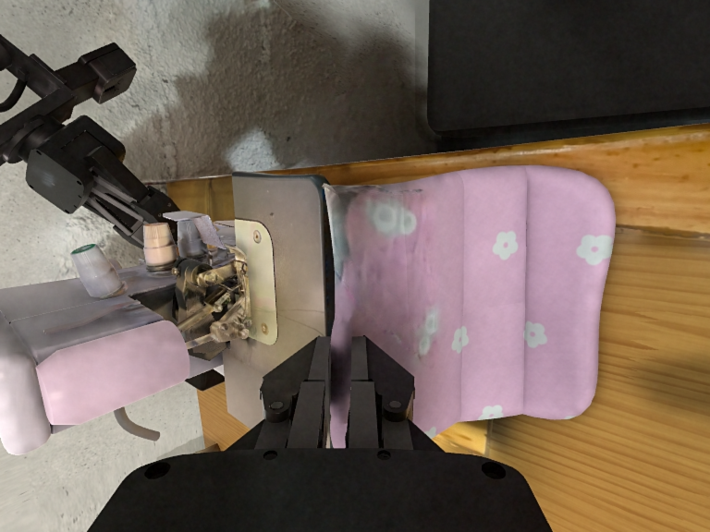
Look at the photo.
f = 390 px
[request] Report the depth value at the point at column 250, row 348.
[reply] 287 millimetres
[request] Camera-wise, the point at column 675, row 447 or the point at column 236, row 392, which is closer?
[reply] the point at column 675, row 447
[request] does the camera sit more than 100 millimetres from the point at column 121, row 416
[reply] yes
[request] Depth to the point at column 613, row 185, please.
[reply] 211 millimetres
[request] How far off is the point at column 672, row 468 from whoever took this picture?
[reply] 218 millimetres
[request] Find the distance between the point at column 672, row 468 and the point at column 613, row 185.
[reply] 160 millimetres
